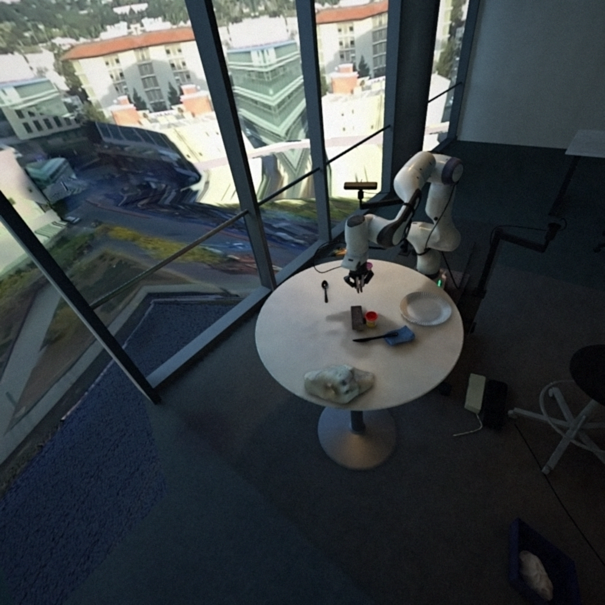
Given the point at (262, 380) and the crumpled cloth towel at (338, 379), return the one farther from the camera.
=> The point at (262, 380).
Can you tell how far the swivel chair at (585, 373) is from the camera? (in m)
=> 1.58m.
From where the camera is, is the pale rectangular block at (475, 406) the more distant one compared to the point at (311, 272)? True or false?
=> True.
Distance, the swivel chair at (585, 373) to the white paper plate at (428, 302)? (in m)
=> 0.89m.
